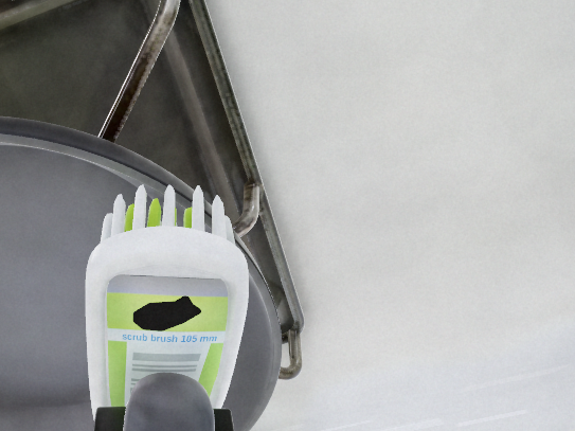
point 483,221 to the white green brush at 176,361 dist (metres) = 0.218
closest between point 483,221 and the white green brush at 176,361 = white green brush at 176,361
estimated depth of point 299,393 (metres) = 0.395
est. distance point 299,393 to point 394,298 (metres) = 0.086
